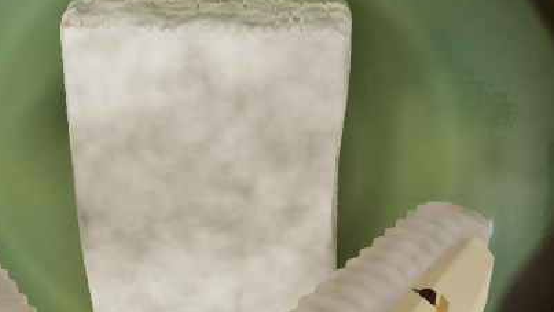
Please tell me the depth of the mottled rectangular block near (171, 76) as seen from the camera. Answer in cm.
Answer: 17.6 centimetres
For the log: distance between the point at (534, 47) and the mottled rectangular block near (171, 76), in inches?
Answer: 3.5 inches
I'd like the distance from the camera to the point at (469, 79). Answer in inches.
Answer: 8.1 inches
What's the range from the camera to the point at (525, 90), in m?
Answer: 0.201 metres
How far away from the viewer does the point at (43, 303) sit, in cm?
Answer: 23.8 centimetres
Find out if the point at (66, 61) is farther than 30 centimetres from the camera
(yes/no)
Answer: No
